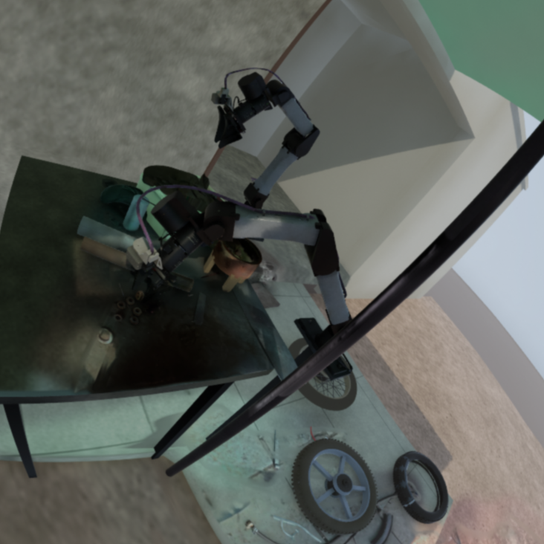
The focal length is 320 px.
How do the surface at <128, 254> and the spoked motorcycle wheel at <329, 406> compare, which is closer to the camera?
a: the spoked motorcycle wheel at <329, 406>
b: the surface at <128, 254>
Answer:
b
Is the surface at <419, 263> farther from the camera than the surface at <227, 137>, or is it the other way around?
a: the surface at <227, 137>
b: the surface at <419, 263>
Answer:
a
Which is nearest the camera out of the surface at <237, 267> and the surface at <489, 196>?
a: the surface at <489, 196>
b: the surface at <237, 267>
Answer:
a
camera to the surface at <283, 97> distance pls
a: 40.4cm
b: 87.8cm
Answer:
b
